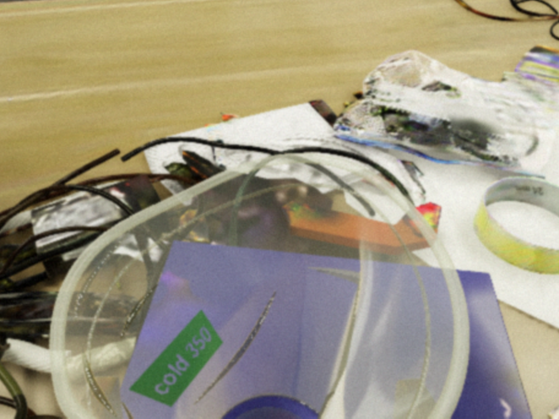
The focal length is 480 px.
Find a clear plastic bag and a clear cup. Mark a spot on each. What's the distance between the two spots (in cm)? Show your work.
Clear plastic bag: at (401, 109), depth ≈ 46.0 cm
Clear cup: at (287, 299), depth ≈ 17.6 cm
Gap across the image ≈ 17.8 cm
Depth gap = 46.0 - 17.6 = 28.4 cm
Distance = √(gap across the image² + depth gap²) = √(17.8² + 28.4²) = 33.5 cm
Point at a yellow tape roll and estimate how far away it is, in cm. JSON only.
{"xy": [497, 243], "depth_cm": 36.0}
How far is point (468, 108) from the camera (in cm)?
48.0
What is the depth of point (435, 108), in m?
0.476
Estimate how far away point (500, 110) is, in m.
0.476
